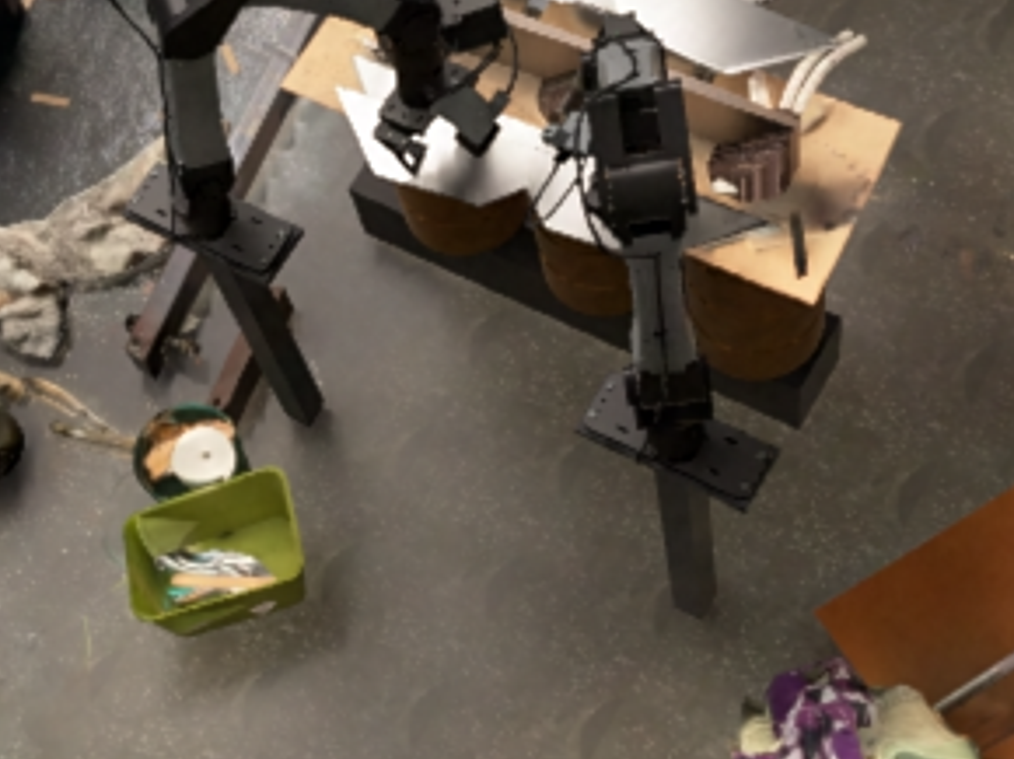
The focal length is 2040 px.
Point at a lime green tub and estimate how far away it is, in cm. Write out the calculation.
Location: (176, 529)
Edges: (129, 586), (296, 530)
Size in the image = √((296 − 129)² + (586 − 530)²) = 176 px
True size ≈ 24.7 cm
Depth = focal length × true size / size in the image = 2040 × 24.7 / 176 = 286.3 cm
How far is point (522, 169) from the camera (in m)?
2.368
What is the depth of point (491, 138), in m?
2.286
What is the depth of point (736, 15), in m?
2.355
